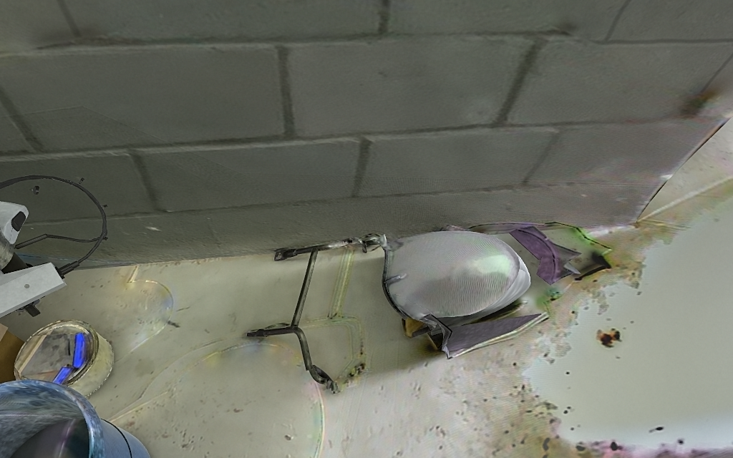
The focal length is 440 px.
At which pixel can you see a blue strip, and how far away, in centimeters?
(81,356), 88.7 centimeters

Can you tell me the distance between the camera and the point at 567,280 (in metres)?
1.195

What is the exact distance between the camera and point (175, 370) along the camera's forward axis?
0.980m

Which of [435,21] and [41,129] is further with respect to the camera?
[41,129]

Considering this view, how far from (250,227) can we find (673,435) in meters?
1.086

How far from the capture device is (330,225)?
1.106 metres

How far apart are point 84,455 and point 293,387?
397 mm

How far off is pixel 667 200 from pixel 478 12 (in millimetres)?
1087

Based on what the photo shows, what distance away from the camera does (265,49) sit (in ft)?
2.247

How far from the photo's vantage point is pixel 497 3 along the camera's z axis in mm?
680

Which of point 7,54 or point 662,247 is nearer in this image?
point 7,54

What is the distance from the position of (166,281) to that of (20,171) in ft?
1.317

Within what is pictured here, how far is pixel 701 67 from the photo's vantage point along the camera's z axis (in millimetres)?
852

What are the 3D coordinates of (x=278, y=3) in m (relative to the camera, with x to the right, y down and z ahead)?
(-0.127, -0.326, 0.629)

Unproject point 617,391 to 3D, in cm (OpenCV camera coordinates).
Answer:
(59.3, 38.3, 103.0)

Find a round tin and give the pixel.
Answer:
[84, 386]

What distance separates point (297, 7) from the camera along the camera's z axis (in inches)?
25.14

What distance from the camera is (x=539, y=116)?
2.940 feet

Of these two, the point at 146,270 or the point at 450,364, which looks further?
the point at 146,270
